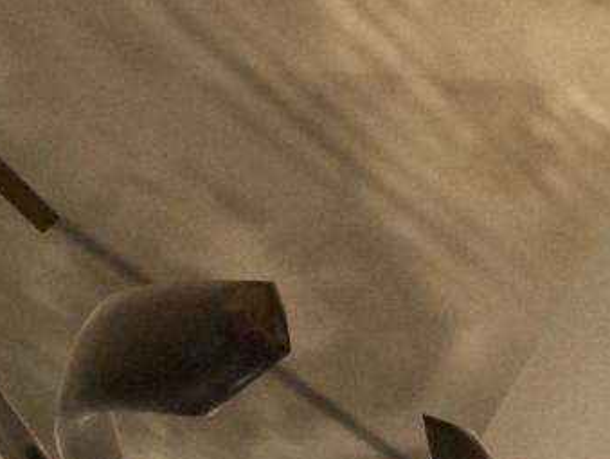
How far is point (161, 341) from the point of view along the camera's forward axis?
0.296ft

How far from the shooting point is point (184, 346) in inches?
3.47

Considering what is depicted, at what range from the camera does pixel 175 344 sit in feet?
0.292

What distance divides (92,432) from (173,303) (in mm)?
23

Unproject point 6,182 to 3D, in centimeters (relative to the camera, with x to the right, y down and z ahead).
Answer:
(-2.0, -0.3, 8.9)

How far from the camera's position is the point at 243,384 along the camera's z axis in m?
0.085

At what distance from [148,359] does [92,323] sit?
0.48 inches

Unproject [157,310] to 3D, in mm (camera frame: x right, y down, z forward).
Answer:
(-10, 6, 93)

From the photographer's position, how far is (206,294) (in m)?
0.092

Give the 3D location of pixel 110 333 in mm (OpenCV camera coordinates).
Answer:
(-14, 8, 96)

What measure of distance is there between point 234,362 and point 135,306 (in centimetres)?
1.4

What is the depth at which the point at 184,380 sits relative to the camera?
86mm

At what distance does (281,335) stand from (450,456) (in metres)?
0.013

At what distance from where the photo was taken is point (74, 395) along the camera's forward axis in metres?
0.096

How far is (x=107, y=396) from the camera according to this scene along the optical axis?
0.091 m

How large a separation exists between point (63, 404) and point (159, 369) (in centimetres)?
1.3

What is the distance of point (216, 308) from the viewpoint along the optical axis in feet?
0.294
